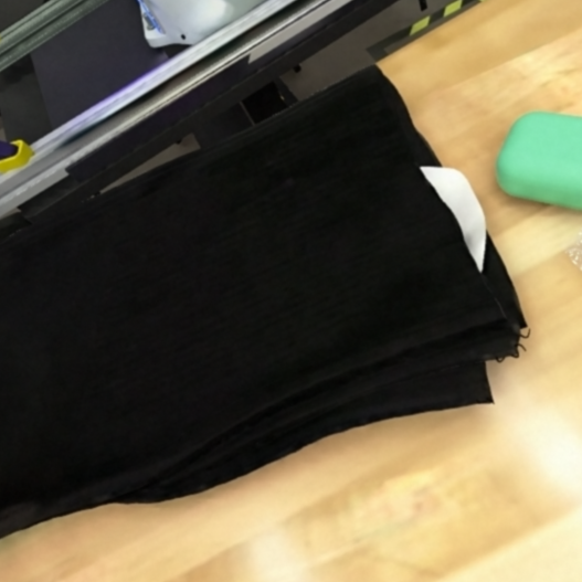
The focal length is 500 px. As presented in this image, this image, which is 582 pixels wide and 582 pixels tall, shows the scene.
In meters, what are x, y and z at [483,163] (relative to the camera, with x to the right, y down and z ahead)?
(0.118, -0.077, 0.294)

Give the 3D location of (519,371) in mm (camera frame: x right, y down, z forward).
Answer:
(112, 39, 233)

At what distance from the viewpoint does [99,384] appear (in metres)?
0.296

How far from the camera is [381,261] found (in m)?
0.256

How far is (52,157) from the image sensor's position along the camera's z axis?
0.507m

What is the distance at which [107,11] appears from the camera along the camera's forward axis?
636 millimetres

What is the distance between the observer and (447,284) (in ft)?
0.770

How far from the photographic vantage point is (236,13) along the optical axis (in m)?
0.493

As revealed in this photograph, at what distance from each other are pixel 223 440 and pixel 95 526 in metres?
0.097

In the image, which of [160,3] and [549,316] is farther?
[160,3]

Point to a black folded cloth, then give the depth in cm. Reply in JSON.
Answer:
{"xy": [127, 348], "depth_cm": 30.0}

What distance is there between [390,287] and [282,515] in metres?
0.124

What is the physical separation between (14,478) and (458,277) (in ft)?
0.858

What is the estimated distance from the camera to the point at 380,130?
29.4 cm

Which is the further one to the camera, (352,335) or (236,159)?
(236,159)

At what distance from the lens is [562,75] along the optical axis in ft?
0.988

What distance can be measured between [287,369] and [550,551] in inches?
5.39

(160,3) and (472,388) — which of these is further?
(160,3)
